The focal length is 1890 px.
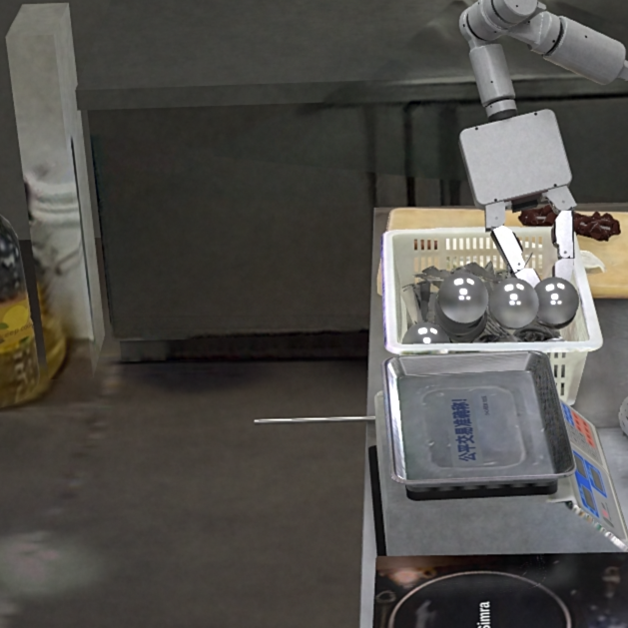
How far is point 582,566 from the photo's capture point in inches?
92.74

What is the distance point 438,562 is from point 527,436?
241 mm

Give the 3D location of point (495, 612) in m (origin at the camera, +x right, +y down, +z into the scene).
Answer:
(0.219, 0.360, 2.279)

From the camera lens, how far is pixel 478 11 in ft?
9.743

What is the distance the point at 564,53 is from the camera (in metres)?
3.008

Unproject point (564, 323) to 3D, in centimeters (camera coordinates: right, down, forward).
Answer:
(38.1, 1.5, 288.3)

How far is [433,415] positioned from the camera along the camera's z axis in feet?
8.455

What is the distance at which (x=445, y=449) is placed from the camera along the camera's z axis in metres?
2.497

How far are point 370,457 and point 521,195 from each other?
52.8 centimetres

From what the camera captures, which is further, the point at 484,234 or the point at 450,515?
the point at 484,234

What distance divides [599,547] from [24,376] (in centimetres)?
229.4

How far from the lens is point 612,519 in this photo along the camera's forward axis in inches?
97.35

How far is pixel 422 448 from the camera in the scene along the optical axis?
8.208ft

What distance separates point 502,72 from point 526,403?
2.116 ft

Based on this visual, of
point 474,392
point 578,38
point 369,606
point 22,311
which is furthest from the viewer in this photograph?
point 22,311

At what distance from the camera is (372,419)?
9.235 feet

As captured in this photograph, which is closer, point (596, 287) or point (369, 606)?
point (369, 606)
